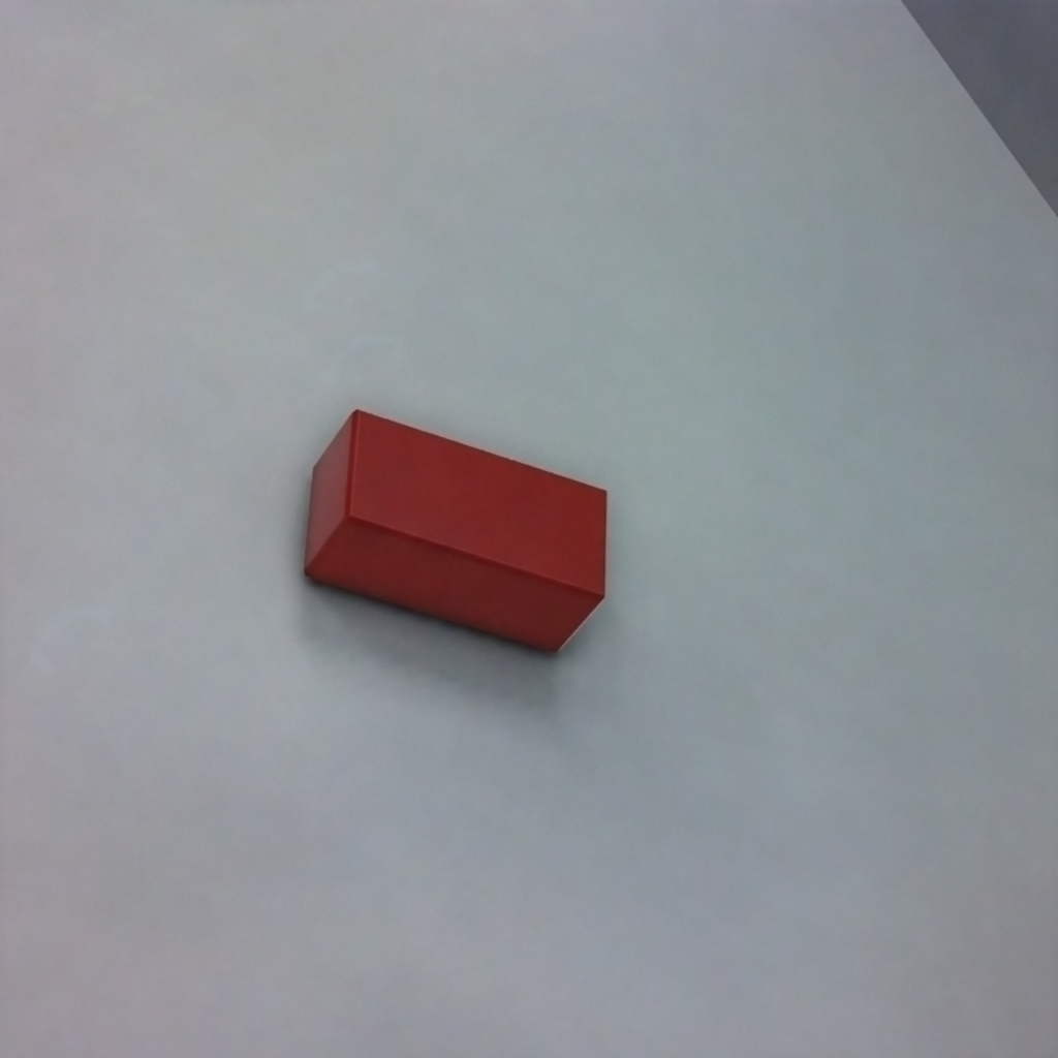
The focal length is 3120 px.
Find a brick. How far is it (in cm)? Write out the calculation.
Pixel: (503, 560)
Opposite edges: (311, 486), (606, 576)
Span in pixels = √((606 − 311)² + (576 − 486)²) = 308 px
Physical span ≈ 4.3 cm
Depth = focal length × physical span / span in pixels = 3120 × 4.3 / 308 = 43.6 cm
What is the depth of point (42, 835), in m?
0.393
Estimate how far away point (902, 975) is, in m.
0.443
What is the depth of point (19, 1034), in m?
0.376
